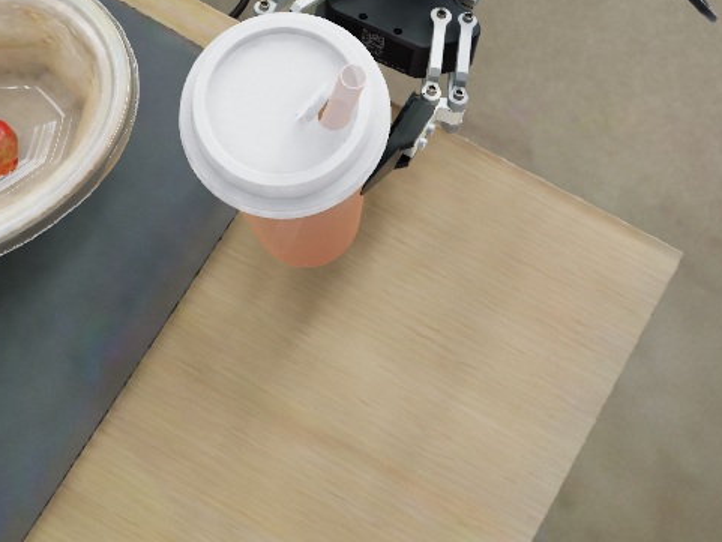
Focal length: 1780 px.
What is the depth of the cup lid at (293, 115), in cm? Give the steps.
Real span ≈ 9.2 cm
Edge pixels: (178, 115), (390, 115)
Span in pixels = 390 - 178 = 212 px
Depth = focal length * real span / span in pixels = 1780 * 9.2 / 212 = 77.2 cm
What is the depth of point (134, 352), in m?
0.930
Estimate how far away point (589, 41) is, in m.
1.768
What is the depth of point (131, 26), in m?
0.986
